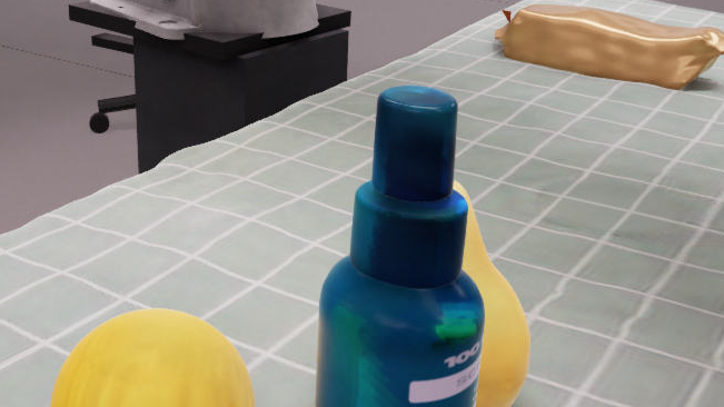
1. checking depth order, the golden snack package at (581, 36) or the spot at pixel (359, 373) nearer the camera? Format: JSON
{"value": "spot at pixel (359, 373)"}
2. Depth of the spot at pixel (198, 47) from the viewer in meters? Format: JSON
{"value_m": 0.855}
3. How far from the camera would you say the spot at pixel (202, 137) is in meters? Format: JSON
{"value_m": 0.907}
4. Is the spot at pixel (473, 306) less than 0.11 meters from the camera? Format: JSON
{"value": false}
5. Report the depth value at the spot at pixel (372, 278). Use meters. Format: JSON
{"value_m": 0.244}
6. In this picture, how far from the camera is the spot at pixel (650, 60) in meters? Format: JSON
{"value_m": 0.793}
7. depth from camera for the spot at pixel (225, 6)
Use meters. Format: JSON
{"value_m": 0.862}
